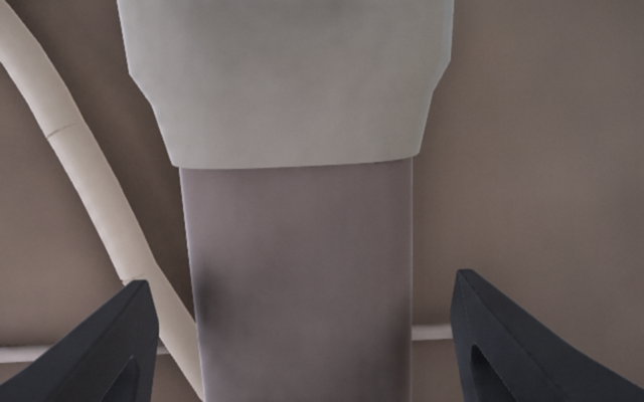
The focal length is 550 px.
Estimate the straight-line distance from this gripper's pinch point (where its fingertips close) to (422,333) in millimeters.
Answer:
53

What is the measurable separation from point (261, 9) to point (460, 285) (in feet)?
0.207

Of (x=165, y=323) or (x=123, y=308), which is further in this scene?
(x=165, y=323)

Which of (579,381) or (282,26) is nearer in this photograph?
(579,381)

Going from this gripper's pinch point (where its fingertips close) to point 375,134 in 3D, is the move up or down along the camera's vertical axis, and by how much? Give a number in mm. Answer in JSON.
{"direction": "up", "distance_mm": 32}

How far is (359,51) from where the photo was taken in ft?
0.309

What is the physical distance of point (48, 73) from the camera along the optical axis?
12.8 cm

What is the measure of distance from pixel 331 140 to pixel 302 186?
0.011m

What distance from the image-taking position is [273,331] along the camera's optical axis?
11.2 centimetres

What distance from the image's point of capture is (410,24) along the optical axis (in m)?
0.095

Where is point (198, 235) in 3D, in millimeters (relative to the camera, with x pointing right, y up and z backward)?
(-25, -7, -110)

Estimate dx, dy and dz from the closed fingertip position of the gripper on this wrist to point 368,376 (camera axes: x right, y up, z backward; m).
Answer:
(0.013, -0.017, -0.002)

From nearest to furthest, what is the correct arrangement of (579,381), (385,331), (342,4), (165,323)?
(579,381), (342,4), (385,331), (165,323)

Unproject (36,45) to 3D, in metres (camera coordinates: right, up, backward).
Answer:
(-0.066, 0.036, -0.129)

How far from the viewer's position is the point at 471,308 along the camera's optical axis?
101 mm

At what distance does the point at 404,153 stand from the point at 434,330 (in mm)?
67

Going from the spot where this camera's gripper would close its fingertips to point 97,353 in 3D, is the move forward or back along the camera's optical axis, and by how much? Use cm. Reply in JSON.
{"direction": "back", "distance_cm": 3.0}

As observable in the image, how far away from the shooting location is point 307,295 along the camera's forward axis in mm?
110

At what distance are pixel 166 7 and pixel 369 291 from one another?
2.54 inches

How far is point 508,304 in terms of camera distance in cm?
9.2

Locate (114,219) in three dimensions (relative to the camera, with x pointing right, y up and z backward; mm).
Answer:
(-50, -4, -132)

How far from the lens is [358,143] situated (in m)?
0.102

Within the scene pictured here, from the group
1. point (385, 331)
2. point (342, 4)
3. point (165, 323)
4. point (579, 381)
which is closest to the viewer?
point (579, 381)

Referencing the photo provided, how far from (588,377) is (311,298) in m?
0.054

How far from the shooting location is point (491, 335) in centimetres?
9.1

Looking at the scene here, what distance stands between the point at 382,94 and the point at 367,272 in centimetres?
3.5
